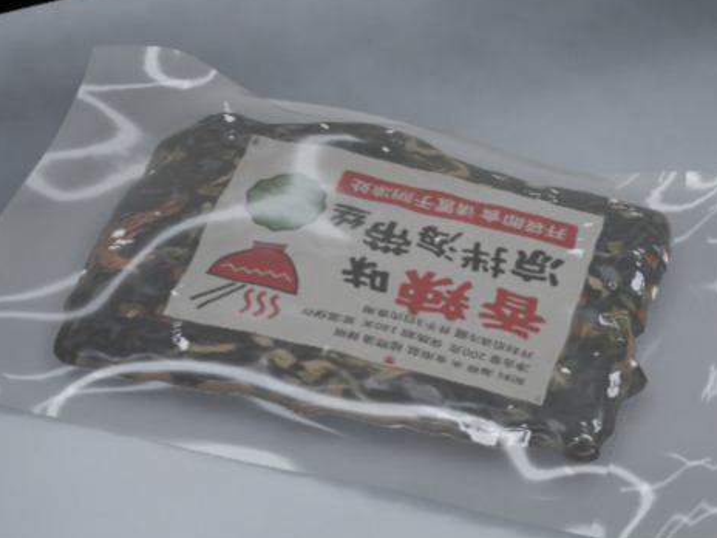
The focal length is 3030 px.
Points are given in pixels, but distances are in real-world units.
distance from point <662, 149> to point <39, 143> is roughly 0.217m
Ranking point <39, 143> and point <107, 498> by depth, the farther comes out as point <39, 143>.
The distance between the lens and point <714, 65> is 1.112m.
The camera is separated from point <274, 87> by 1.075m.
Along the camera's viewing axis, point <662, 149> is 1.064m out.
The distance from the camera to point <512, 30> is 1.120m.
